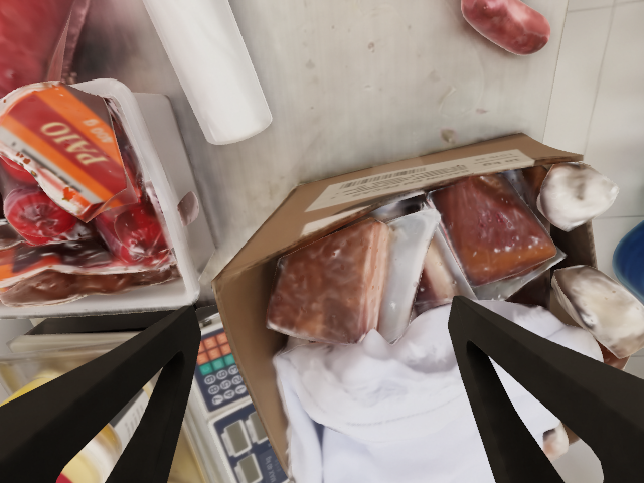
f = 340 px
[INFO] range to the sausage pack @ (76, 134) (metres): 0.227
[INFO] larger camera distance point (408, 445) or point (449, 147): point (449, 147)
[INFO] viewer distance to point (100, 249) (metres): 0.331
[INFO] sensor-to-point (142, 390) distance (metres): 0.405
